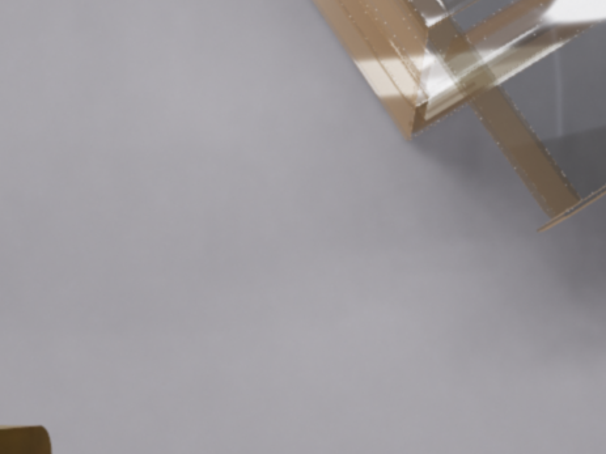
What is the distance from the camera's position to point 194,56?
34.3 centimetres

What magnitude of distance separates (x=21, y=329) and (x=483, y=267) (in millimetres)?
184

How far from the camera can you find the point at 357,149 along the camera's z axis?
0.329m

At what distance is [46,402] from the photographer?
0.318 m

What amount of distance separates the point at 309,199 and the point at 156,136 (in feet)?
0.230

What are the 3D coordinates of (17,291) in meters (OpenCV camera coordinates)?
(-0.114, 0.025, 0.328)

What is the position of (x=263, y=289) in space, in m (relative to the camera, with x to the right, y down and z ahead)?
(-0.015, 0.025, 0.320)

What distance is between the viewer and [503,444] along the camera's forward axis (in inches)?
11.86

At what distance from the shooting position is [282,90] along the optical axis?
13.25 inches

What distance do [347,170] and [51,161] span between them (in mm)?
124

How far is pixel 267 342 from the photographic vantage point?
31.6 cm

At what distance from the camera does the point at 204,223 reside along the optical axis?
0.327 m

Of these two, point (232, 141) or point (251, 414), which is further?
point (232, 141)

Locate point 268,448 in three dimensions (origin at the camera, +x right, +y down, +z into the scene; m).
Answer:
(-0.013, 0.083, 0.308)

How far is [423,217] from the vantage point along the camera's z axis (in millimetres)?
321

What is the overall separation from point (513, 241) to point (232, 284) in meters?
0.113

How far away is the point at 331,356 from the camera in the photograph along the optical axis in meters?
0.313

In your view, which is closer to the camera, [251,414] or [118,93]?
[251,414]

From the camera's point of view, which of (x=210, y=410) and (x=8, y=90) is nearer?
(x=210, y=410)

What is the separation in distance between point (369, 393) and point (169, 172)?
121 millimetres

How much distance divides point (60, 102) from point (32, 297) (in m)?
0.083
